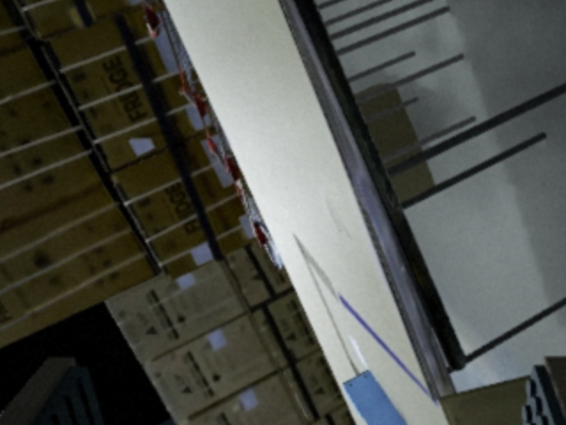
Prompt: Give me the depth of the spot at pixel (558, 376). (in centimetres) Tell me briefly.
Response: Estimated at 9.2 cm.

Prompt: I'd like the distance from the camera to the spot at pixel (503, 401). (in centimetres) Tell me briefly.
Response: About 59.5 cm from the camera.

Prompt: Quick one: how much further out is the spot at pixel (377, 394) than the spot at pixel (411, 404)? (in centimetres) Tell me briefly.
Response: 19.4 cm, approximately.

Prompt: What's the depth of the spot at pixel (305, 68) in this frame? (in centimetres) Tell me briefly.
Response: Depth: 54.2 cm.

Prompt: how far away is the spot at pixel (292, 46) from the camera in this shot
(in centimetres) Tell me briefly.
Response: Close to 55.1 cm.

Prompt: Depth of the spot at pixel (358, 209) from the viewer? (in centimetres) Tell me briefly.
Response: That's 58.6 cm.

